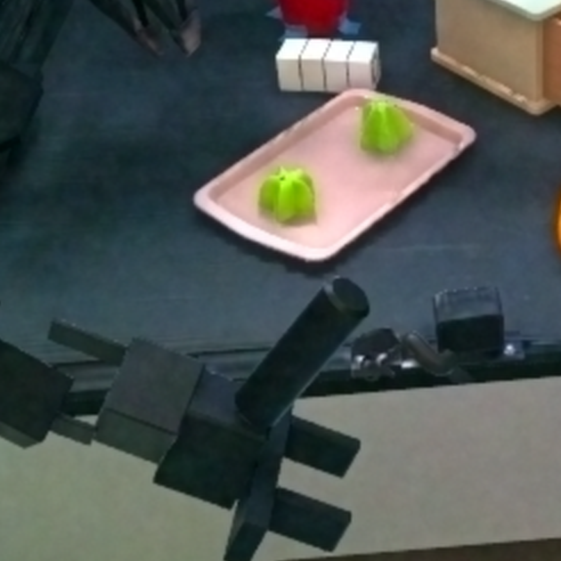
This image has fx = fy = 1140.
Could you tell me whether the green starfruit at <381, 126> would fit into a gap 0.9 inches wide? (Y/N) N.
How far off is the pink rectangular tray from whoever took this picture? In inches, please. 37.3
